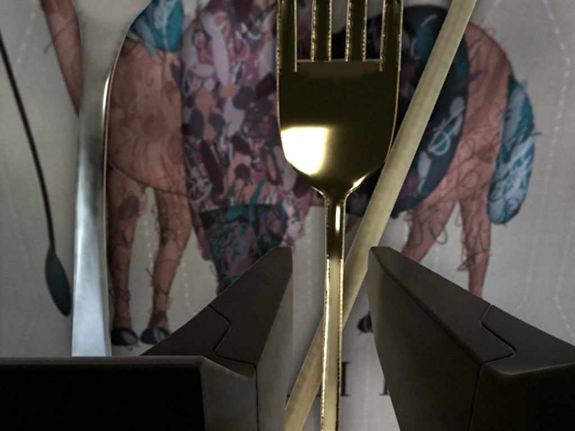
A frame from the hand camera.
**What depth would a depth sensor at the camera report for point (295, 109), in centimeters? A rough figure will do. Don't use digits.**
Eleven centimetres.

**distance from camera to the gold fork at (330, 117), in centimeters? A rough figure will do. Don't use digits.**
Eleven centimetres.

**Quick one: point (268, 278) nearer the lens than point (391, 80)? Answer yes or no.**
Yes.

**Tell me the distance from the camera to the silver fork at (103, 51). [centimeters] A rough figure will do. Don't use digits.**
Ten centimetres.

